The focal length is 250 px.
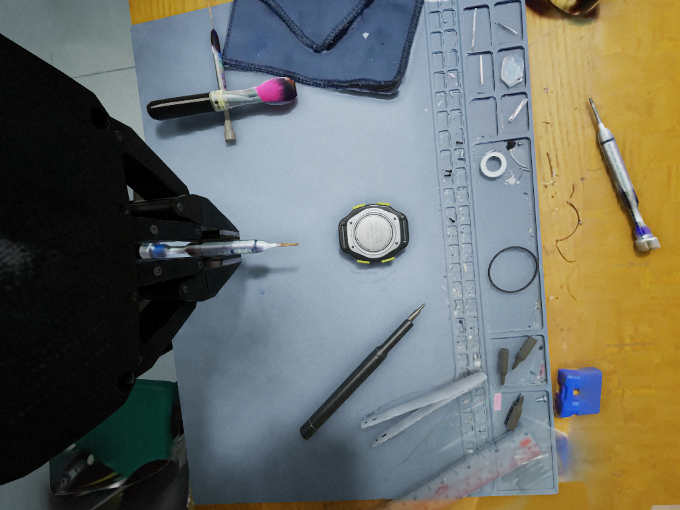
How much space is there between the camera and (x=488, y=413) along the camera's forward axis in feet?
0.60

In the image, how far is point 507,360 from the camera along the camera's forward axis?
175 mm

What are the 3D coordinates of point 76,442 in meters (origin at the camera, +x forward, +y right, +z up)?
(0.605, -0.636, -0.452)

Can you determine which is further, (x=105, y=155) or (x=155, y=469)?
(x=155, y=469)

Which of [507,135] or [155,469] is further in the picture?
[155,469]

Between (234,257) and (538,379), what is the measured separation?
22.6 centimetres

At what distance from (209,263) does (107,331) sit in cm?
8.2

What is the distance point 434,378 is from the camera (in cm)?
18.6

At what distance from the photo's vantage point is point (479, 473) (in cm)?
18.4

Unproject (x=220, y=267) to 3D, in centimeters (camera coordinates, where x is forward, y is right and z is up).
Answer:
(13.6, -6.5, -0.7)

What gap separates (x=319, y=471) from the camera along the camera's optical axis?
198mm

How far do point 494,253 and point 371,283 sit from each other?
0.293 ft

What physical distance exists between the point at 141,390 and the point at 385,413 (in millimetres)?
659

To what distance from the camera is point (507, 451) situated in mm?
181

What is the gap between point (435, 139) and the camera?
177mm

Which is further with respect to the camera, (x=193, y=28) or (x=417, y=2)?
(x=193, y=28)

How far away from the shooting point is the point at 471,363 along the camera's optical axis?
0.18 meters
